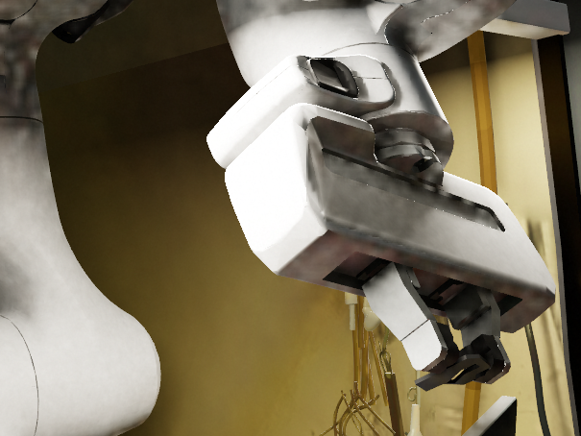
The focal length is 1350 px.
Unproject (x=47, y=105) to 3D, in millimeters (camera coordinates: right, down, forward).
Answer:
(-218, -101, 1218)

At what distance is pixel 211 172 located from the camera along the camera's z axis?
109.8 cm

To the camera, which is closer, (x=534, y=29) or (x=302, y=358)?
(x=534, y=29)

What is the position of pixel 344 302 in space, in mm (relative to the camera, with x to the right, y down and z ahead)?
(41, 64, 1019)

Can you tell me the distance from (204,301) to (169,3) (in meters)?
0.25

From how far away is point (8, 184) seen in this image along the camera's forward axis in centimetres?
97.8

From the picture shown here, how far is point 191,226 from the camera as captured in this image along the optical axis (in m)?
1.11

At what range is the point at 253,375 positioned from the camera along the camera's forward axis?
3.535 feet

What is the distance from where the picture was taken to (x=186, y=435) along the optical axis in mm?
1125

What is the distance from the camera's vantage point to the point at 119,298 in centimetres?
116.9

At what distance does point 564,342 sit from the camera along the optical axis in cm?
89.6

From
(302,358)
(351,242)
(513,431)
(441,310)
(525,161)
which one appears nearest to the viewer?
(351,242)

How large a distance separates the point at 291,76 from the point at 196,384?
544 millimetres

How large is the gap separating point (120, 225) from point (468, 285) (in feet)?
1.82

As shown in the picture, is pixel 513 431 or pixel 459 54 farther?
pixel 459 54

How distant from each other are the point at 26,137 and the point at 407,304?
0.47 meters

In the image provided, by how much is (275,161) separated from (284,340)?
1.559 ft

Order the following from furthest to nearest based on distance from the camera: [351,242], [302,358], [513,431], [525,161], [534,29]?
[302,358]
[525,161]
[534,29]
[513,431]
[351,242]

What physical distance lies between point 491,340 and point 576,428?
0.28m

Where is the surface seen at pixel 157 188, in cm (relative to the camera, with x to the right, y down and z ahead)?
(-11.1, -2.4, 113.6)

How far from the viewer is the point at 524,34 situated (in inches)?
34.17

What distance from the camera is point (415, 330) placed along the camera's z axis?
612mm
